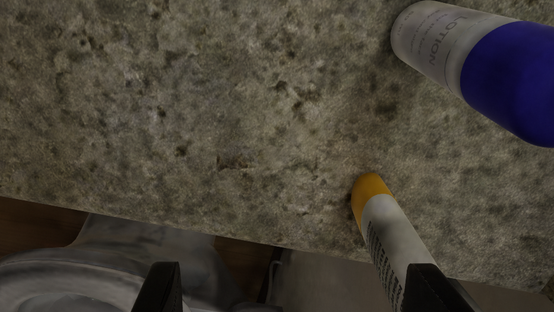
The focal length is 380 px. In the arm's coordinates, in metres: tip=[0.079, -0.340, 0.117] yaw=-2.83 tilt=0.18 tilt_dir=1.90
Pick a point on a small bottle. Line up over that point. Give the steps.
Small bottle: pixel (442, 35)
Going straight down, the gripper lands at: (267, 110)
Offset right in the image ≈ 0.072 m
Offset up in the image ≈ 0.056 m
Image right, in the arm's axes = (cos(yaw), sin(yaw)) = (cos(-2.83), sin(-2.83)) = (-0.952, -0.307)
Image up, in the arm's axes = (-sin(yaw), cos(yaw)) = (0.307, -0.952)
Move = offset right × image right + offset up × image up = 0.072 × (-0.952, -0.307) + 0.056 × (0.307, -0.952) = (-0.051, -0.075) m
Goal = tip + move = (0.079, -0.340) + (-0.051, -0.075) = (0.028, -0.415) m
Length of the move = √((-0.051)² + (-0.075)²) = 0.091 m
Lined up to begin with (within 0.02 m)? 0.091 ≥ 0.02, so no
